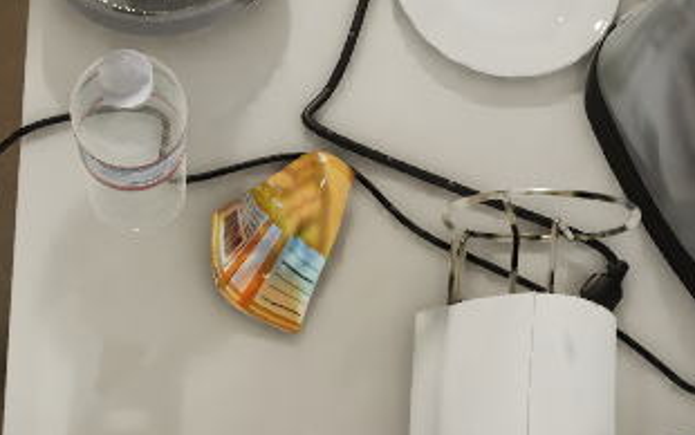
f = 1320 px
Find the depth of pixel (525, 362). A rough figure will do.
The camera is 76 cm from pixel (525, 362).
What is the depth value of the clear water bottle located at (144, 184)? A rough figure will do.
Approximately 77 cm.
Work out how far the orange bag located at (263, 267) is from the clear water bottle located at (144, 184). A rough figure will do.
Somewhere around 12 cm.
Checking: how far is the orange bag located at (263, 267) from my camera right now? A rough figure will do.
85 cm or so.
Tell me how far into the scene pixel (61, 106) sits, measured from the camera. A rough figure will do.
About 89 cm from the camera.
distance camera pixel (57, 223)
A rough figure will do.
Somewhere near 86 cm.
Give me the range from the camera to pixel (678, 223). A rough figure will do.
The depth is 87 cm.
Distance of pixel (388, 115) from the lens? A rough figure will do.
Maybe 91 cm.
